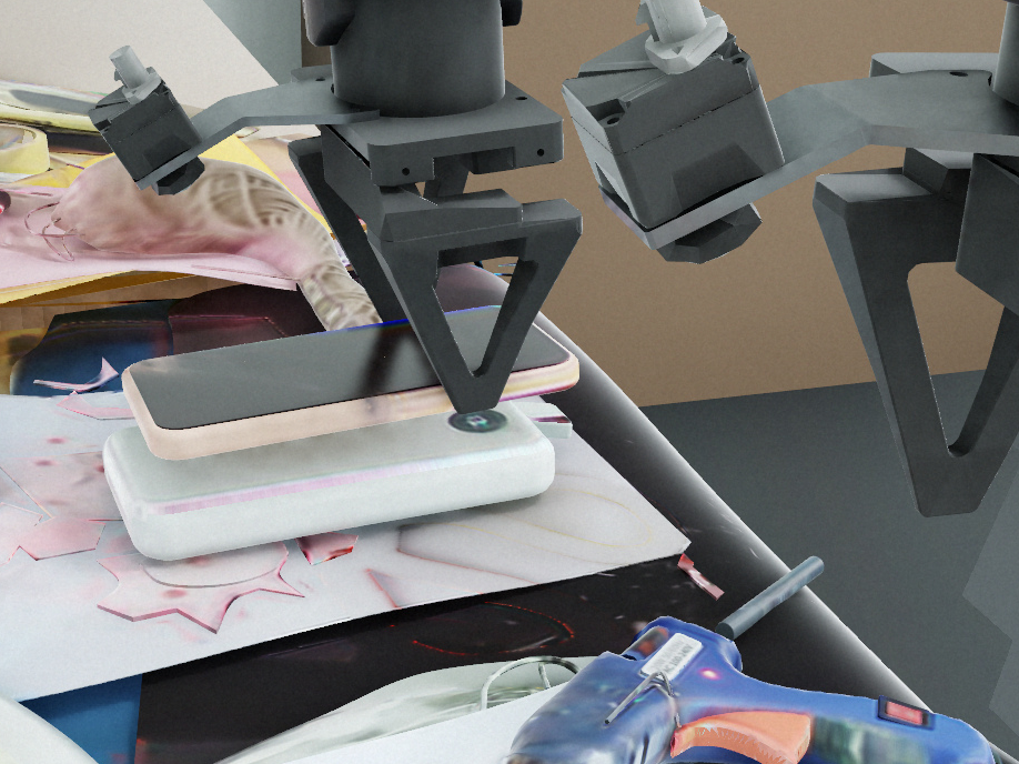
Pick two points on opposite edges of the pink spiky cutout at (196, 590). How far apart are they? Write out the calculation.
Physical size ≈ 5.8 cm
Endpoints: (102, 599), (287, 583)
Size in pixels = √((287 − 102)² + (599 − 583)²) = 186 px
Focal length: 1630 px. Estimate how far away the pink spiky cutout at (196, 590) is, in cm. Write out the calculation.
Distance = focal length × physical size ÷ size in pixels = 1630 × 5.8 ÷ 186 = 50.8 cm
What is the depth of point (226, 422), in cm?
52.8
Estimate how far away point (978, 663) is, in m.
2.021
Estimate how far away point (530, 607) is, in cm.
53.8
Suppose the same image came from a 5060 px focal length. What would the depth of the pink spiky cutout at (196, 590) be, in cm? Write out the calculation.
Distance = focal length × physical size ÷ size in pixels = 5060 × 5.8 ÷ 186 = 157.8 cm
